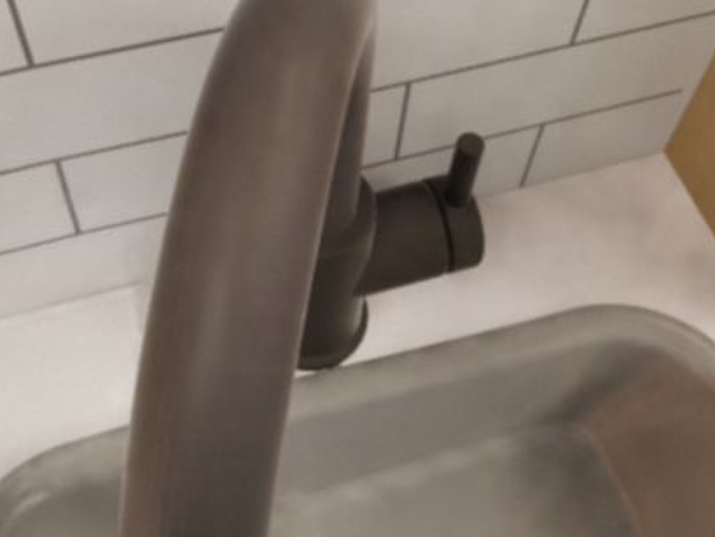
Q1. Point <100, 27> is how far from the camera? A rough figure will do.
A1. 0.24 m

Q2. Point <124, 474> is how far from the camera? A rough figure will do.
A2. 0.14 m

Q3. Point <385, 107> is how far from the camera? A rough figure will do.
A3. 0.30 m

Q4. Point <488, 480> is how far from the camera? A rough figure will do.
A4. 0.38 m

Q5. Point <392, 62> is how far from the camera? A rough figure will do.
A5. 0.28 m

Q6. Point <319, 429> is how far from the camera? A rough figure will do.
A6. 0.33 m

